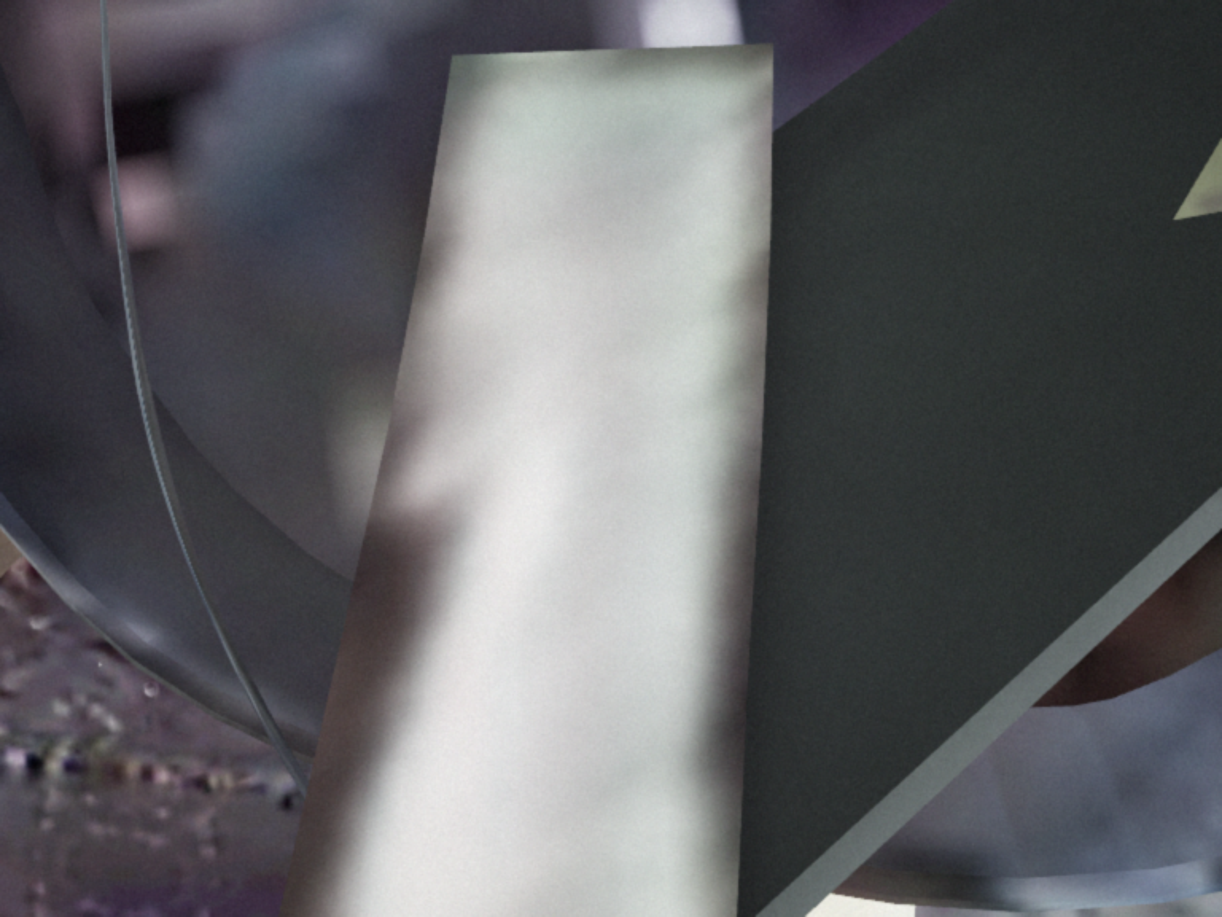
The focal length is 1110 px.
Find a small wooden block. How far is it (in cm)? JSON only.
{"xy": [607, 718], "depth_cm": 11.8}
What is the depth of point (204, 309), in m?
0.235
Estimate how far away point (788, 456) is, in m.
0.139
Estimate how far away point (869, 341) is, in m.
0.147
